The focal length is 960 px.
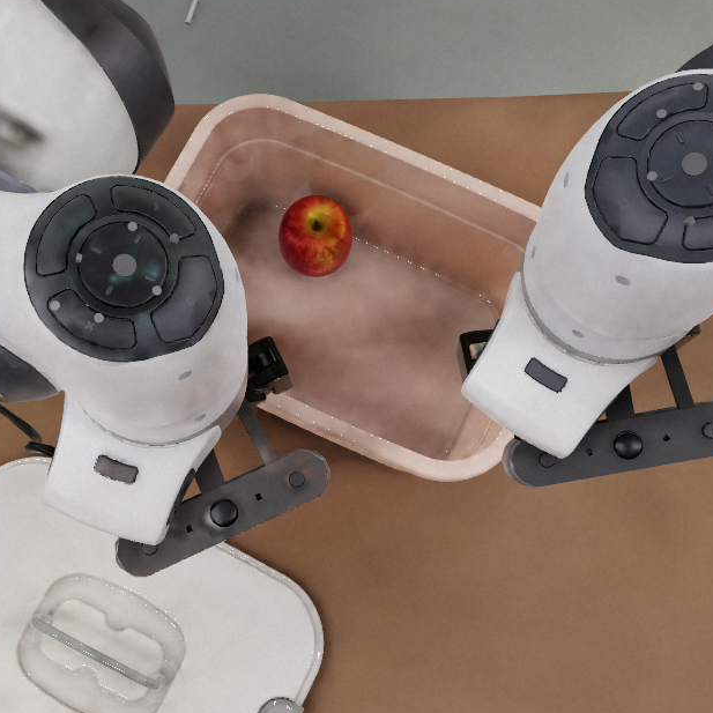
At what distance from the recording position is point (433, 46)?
1815mm

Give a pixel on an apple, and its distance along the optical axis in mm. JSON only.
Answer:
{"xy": [320, 221], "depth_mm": 842}

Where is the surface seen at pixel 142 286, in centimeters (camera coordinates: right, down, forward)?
(-7.6, -2.5, 34.0)

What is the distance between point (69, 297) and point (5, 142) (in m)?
0.090

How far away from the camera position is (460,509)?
2.763 feet

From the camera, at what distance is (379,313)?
886mm

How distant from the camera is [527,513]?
0.845 metres

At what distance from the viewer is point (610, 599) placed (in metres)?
0.829

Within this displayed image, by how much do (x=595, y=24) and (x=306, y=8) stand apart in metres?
0.549

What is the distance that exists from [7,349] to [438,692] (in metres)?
0.547

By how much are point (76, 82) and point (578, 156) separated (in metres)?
0.204

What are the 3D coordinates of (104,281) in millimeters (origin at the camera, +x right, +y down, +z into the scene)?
(-89, -27, 337)

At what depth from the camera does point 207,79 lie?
1763 mm

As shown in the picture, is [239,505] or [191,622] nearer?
[239,505]

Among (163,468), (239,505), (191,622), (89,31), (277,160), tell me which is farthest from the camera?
(277,160)

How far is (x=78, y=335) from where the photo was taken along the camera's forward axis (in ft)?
1.092

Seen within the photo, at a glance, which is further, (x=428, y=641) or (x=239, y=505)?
(x=428, y=641)

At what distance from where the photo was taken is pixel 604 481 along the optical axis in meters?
0.859
